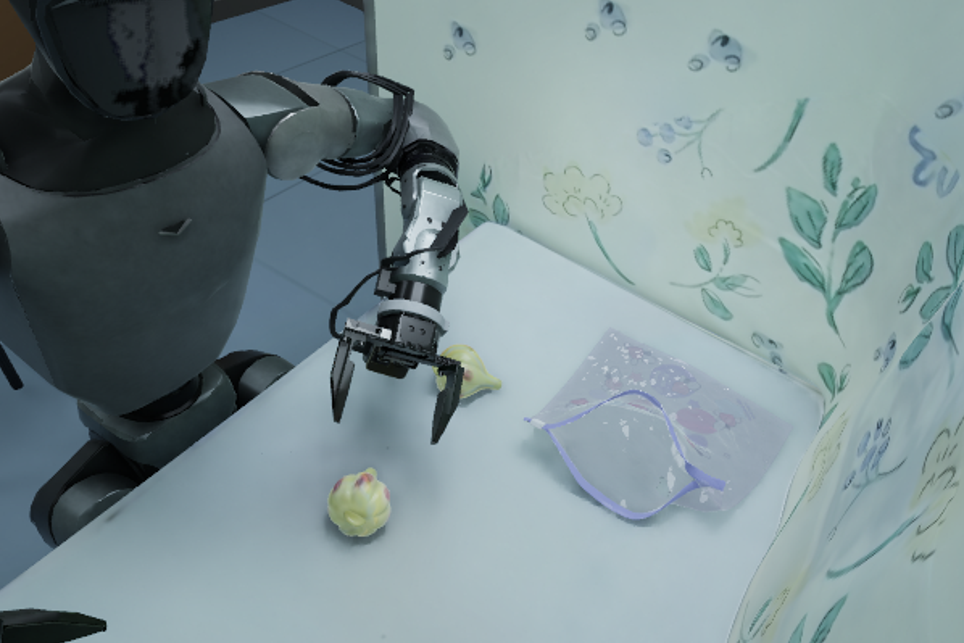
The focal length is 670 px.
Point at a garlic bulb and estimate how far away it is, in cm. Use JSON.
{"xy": [360, 510], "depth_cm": 63.3}
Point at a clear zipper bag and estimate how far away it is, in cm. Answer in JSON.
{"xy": [697, 448], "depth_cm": 74.5}
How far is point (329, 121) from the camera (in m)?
0.607
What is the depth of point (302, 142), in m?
0.586
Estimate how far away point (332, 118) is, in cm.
61.2
